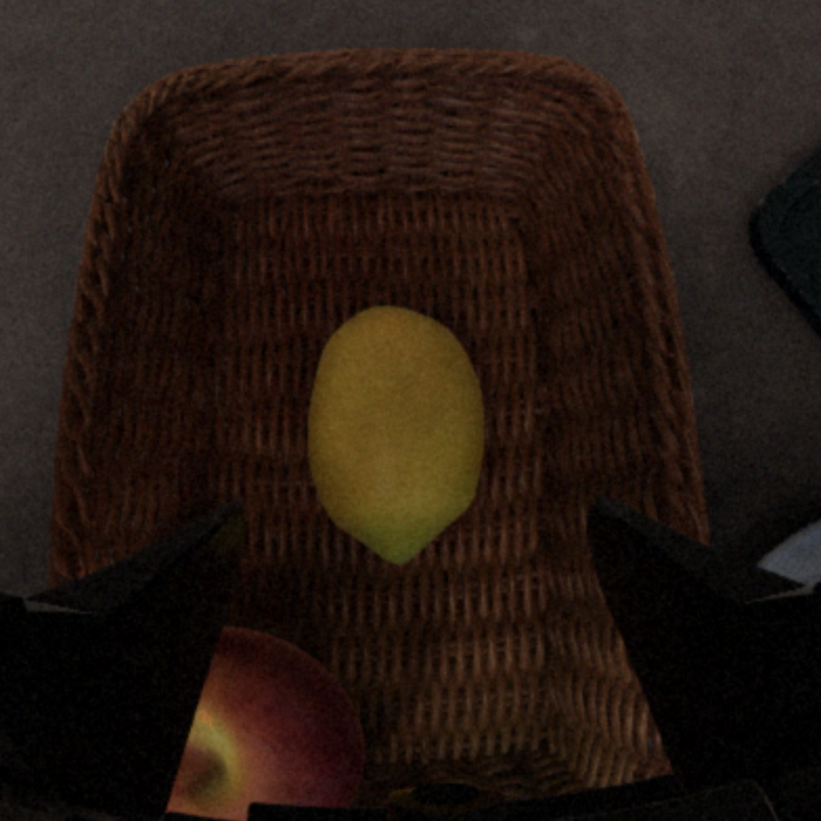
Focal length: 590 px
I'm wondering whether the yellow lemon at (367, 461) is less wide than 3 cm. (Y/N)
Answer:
N
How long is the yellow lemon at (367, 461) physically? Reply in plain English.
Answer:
The maximum extent of the yellow lemon at (367, 461) is roughly 7.5 cm.
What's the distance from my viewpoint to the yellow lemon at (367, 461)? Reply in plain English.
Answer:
The z-distance from the camera to the yellow lemon at (367, 461) is 15.5 cm.
